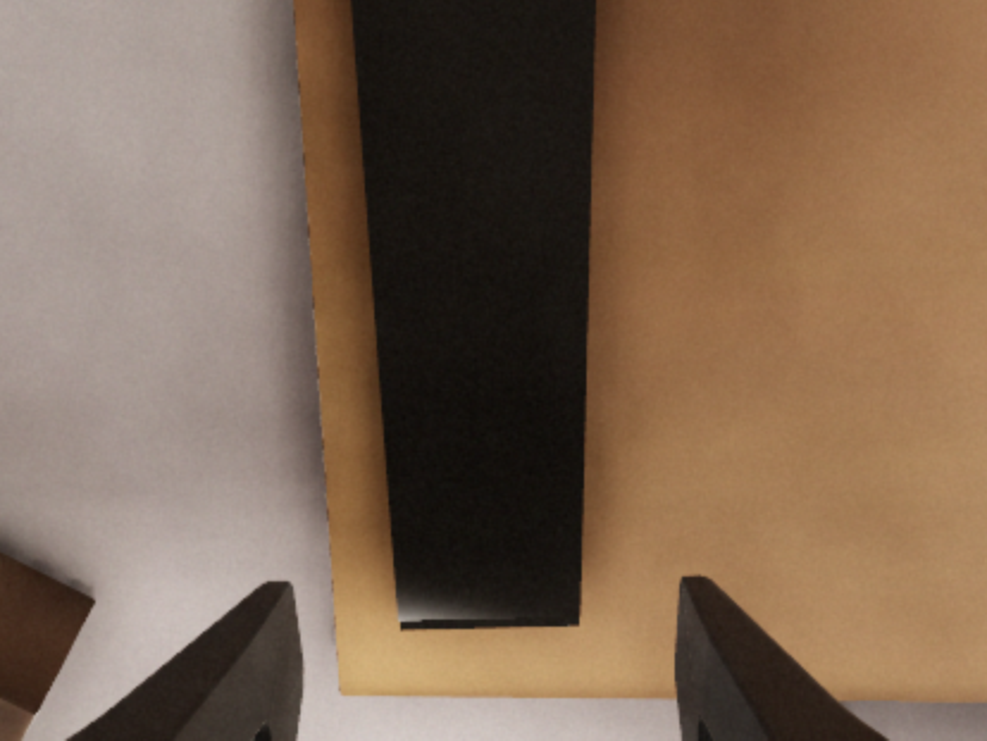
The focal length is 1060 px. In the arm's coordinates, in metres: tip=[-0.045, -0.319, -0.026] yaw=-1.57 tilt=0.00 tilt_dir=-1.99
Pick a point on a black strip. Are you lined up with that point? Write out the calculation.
Black strip: at (451, 156)
Going straight down, the gripper lands at: (491, 522)
Offset right in the image ≈ -0.003 m
Offset up in the image ≈ 0.048 m
Image right, in the arm's axes = (cos(yaw), sin(yaw)) = (cos(-1.57), sin(-1.57)) = (0.001, -1.000)
Image up, in the arm's axes = (-sin(yaw), cos(yaw)) = (1.000, 0.001)
Move = offset right · image right + offset up · image up = -0.003 · (0.001, -1.000) + 0.048 · (1.000, 0.001) = (0.048, 0.003) m
Goal = tip + move = (-0.045, -0.319) + (0.048, 0.003) = (0.003, -0.316) m
Distance to move = √(0.048² + 0.003²) = 0.048 m
Lined up (within 0.02 m)? 0.048 ≥ 0.02, so no
